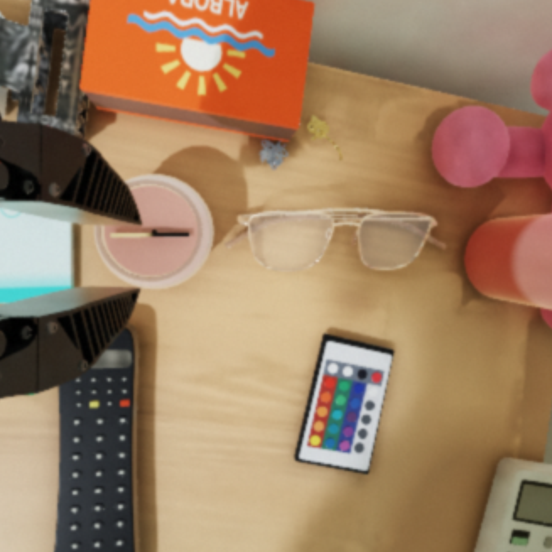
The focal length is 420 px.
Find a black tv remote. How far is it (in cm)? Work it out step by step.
Position in the image: (98, 492)
Opposite edges: (59, 468), (136, 470)
Apparent span = √((136 − 59)² + (470 − 468)²) = 77 px
Physical span ≈ 4.6 cm
Distance from the camera = focal length × physical span ÷ apparent span = 420 × 4.6 ÷ 77 = 25.1 cm
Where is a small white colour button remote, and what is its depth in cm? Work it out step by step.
Position in the image: (345, 443)
Opposite edges: (330, 467), (358, 341)
Apparent span = √((358 − 330)² + (467 − 341)²) = 129 px
Physical span ≈ 9.2 cm
Distance from the camera = focal length × physical span ÷ apparent span = 420 × 9.2 ÷ 129 = 30.0 cm
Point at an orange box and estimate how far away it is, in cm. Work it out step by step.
Position in the image: (227, 76)
Opposite edges: (87, 28), (306, 66)
Apparent span = √((306 − 87)² + (66 − 28)²) = 222 px
Physical span ≈ 12.6 cm
Distance from the camera = focal length × physical span ÷ apparent span = 420 × 12.6 ÷ 222 = 23.8 cm
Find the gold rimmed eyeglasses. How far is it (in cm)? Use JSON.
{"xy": [277, 238], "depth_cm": 28.2}
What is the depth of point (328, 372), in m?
0.296
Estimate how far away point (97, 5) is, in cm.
23.4
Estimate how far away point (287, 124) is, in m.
0.255
